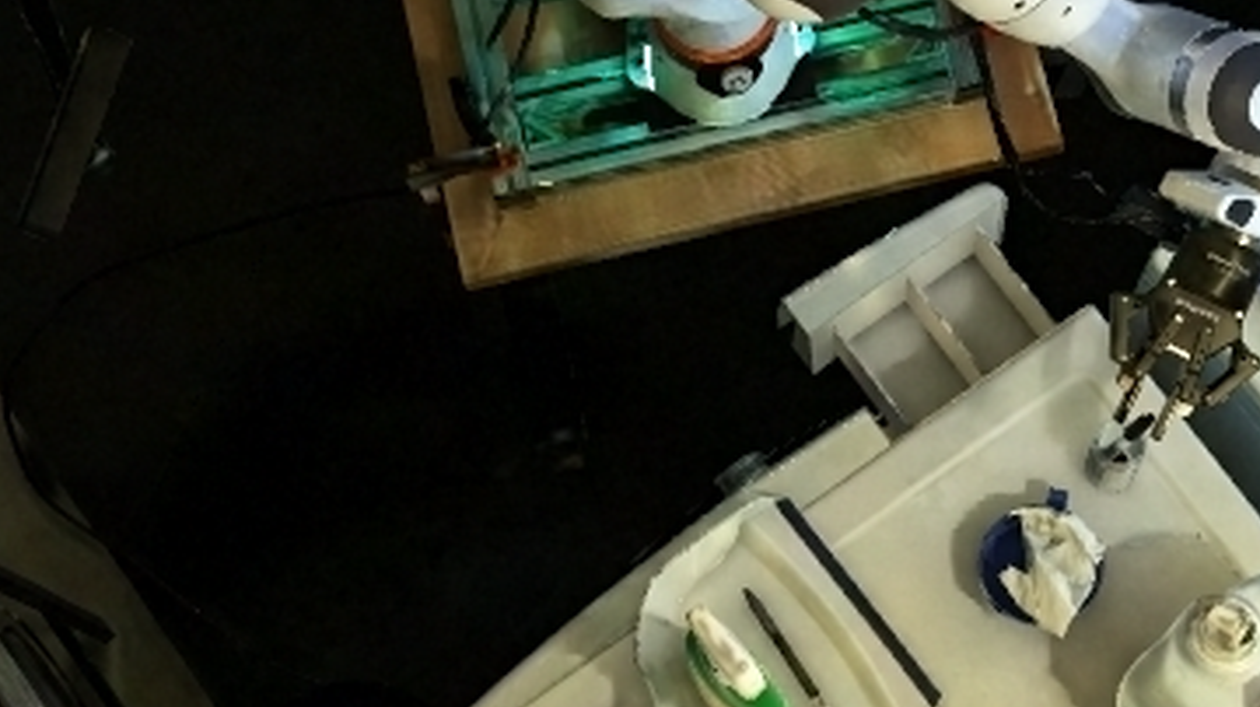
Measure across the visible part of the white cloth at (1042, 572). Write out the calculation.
Real size ≈ 9.3 cm
Edge pixels: (1029, 615), (1063, 511)
Apparent size = √((1063 - 1029)² + (615 - 511)²) = 109 px
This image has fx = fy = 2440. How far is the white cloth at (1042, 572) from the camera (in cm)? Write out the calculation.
Distance = focal length × real size / apparent size = 2440 × 9.3 / 109 = 208.2 cm
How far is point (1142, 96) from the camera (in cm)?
198.1
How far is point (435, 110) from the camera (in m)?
2.471
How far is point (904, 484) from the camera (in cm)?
216.9
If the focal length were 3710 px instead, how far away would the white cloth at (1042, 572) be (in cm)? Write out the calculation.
Distance = focal length × real size / apparent size = 3710 × 9.3 / 109 = 316.5 cm
